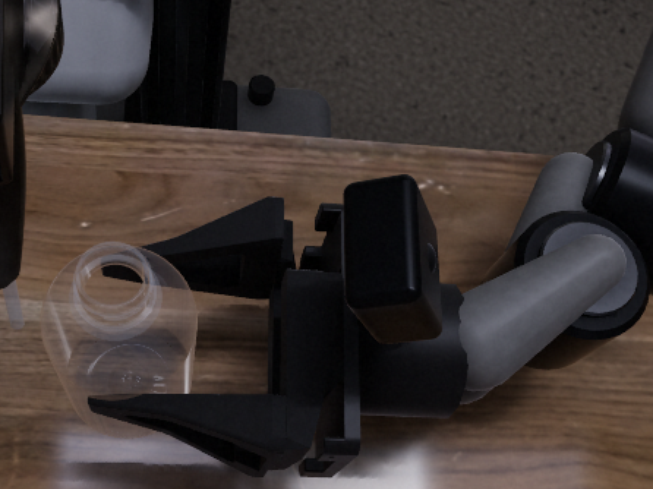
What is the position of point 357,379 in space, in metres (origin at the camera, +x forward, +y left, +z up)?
(0.305, -0.012, -0.050)

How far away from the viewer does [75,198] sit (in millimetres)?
434

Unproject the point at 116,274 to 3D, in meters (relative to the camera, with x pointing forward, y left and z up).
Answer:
(0.344, 0.089, -0.013)

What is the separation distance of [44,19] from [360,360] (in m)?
0.225

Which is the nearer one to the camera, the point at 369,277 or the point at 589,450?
the point at 369,277

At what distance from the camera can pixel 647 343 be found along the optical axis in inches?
18.08

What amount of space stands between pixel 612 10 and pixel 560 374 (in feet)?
4.905

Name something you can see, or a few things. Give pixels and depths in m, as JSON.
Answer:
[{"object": "clear dispenser bottle", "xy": [120, 327], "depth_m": 0.280}]

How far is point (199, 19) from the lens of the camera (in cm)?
91.7

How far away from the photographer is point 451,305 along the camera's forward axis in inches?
13.07

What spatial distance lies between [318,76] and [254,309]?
1196 millimetres

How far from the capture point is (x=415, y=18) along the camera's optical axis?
5.474 ft

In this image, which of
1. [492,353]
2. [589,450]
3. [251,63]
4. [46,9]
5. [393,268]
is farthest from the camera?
[251,63]

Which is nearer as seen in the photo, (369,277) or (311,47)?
(369,277)

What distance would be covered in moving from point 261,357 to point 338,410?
11.2cm

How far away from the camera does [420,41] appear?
164.7 centimetres

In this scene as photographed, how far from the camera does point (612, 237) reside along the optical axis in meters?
0.354

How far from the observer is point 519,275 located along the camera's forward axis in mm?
335
